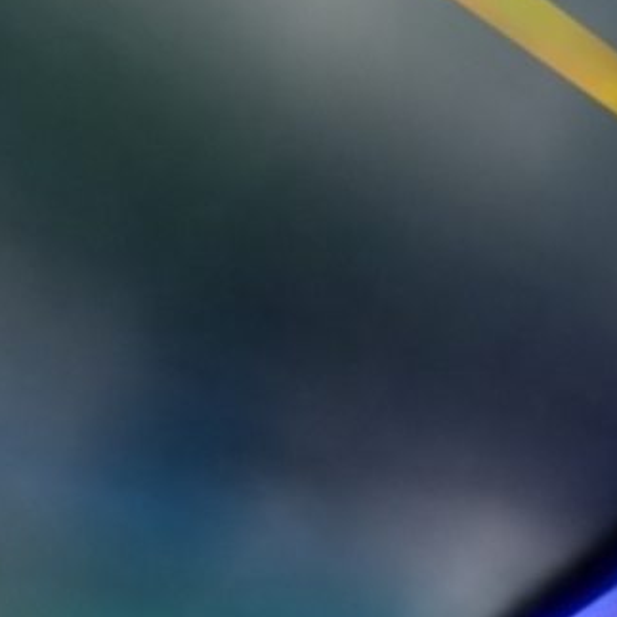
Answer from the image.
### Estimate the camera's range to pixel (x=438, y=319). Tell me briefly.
Maybe 136 millimeters.

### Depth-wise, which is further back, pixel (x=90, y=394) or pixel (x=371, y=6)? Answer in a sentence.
Pixel (x=90, y=394) is more distant.

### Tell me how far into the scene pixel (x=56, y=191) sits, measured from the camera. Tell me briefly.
About 114 millimeters from the camera.

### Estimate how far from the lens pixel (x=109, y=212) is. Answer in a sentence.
That's 117 millimeters.

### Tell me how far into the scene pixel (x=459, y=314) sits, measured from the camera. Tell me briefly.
136 millimeters.

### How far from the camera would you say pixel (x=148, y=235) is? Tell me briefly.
Maybe 121 millimeters.

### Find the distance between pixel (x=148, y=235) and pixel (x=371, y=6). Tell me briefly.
Around 59 millimeters, point to point.

